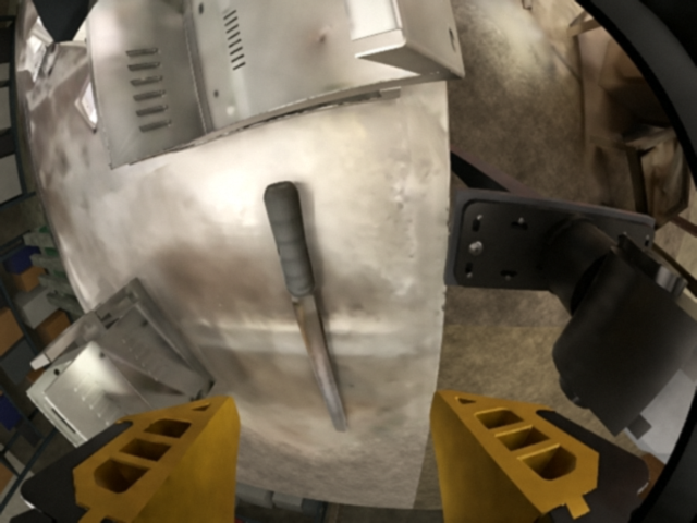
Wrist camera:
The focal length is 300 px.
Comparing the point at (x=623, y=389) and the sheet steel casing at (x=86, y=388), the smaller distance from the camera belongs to the point at (x=623, y=389).
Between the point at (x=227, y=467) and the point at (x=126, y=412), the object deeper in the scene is the point at (x=126, y=412).
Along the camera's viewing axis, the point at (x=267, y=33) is 0.158 m out.
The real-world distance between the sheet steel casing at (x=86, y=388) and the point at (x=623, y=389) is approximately 0.441 m.
